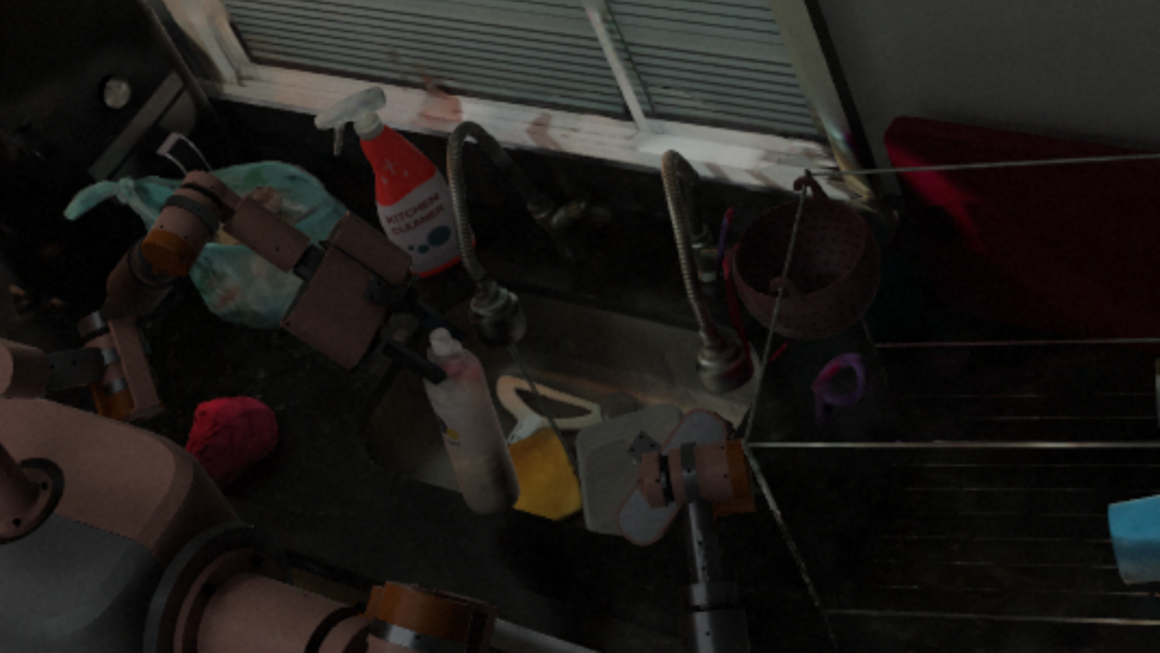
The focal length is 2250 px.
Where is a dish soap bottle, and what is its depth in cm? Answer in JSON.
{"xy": [478, 417], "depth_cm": 231.4}
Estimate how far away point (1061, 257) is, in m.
2.247
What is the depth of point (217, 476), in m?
2.618
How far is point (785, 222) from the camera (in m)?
2.200
